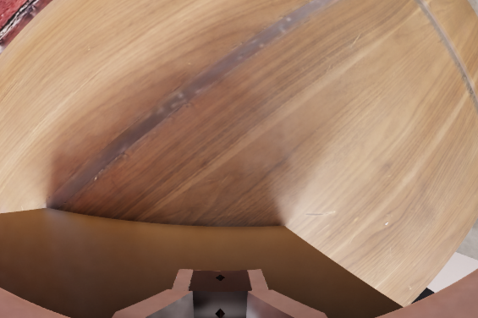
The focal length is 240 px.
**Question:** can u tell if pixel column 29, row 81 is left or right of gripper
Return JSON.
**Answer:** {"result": "left"}

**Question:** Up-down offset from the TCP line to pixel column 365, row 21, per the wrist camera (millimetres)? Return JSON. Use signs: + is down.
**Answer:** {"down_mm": -227}

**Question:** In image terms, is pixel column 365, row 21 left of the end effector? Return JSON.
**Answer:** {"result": false}

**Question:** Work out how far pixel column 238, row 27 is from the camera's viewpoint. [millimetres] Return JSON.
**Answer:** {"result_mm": 264}

